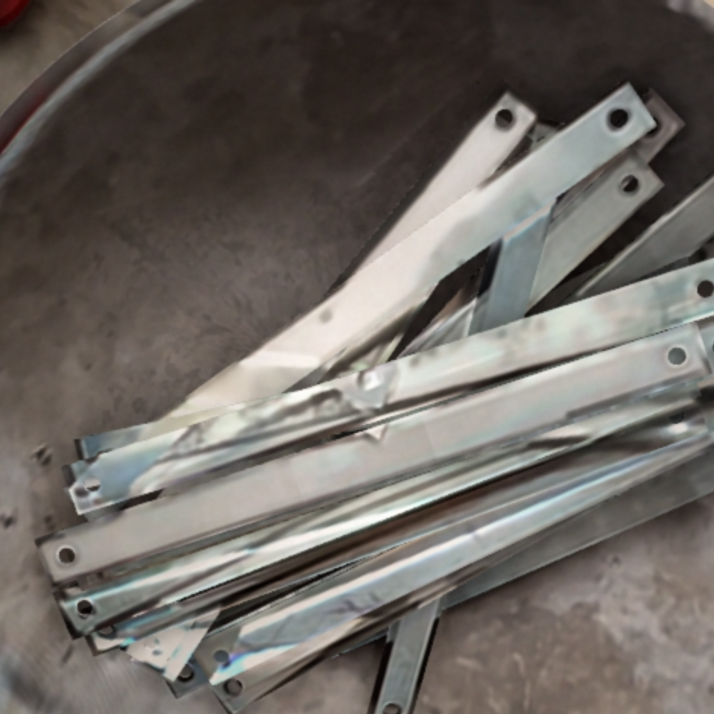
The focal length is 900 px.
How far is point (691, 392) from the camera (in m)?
0.310
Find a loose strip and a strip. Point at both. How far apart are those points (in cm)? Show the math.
Loose strip: pixel (334, 401), depth ~ 31.2 cm
Strip: pixel (280, 371), depth ~ 31.5 cm
Offset in the image plane ~ 2.2 cm
Depth offset = 31.5 - 31.2 = 0.3 cm
Total distance = sqrt(offset in the image plane**2 + depth offset**2) = sqrt(2.2**2 + 0.3**2) = 2.2 cm
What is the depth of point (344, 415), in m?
0.313
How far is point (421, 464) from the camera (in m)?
0.309
